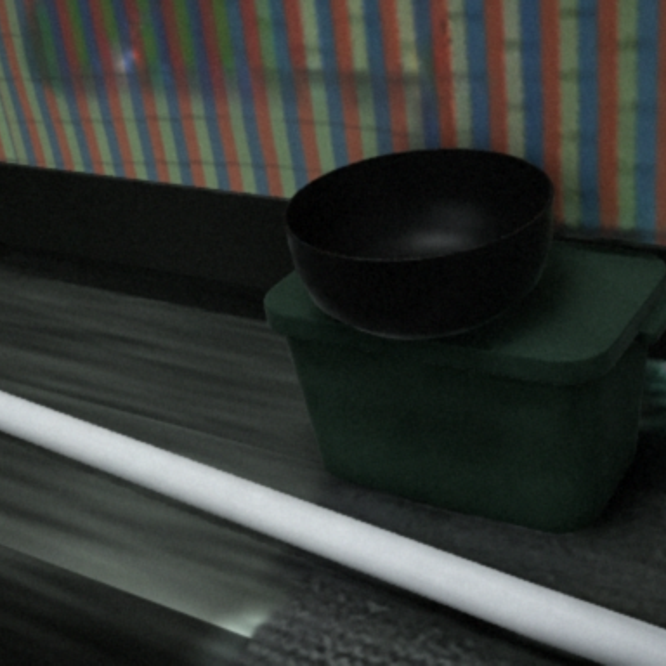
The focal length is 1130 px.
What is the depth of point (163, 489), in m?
0.869
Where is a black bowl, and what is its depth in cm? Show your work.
Pixel: (474, 254)
Opposite edges: (293, 257), (553, 231)
Apparent size = √((553 − 293)² + (257 − 231)²) = 261 px
Actual size ≈ 16.7 cm
Depth = focal length × actual size / apparent size = 1130 × 16.7 / 261 = 72.3 cm
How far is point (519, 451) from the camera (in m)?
0.767
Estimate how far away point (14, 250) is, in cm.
135.8
